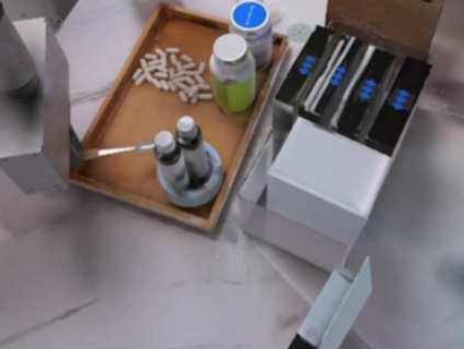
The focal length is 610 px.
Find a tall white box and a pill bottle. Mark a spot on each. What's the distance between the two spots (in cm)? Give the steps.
Tall white box: pixel (325, 189), depth ≈ 52.3 cm
Pill bottle: pixel (231, 85), depth ≈ 71.1 cm
Difference across the image ≈ 12.5 cm
Depth difference = 71.1 - 52.3 = 18.8 cm
Total distance = sqrt(difference across the image^2 + depth difference^2) = sqrt(12.5^2 + 18.8^2) = 22.6 cm
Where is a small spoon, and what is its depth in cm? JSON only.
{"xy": [146, 145], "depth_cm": 71.0}
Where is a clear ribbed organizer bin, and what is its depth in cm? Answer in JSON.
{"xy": [297, 242], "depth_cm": 63.6}
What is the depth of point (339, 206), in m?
0.515
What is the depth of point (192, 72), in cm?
79.9
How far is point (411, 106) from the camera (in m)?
0.577
